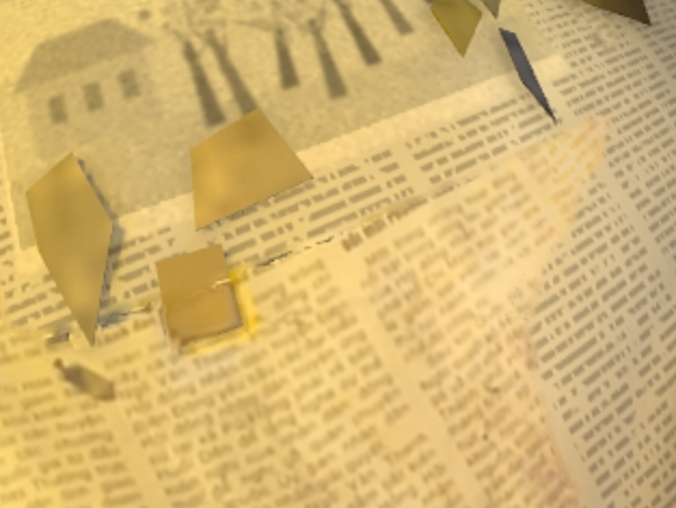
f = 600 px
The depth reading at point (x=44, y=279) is 126 mm.
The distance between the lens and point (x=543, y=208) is 155 mm.
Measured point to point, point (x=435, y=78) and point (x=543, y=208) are 46 mm apart.
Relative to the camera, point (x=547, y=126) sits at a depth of 165 mm.
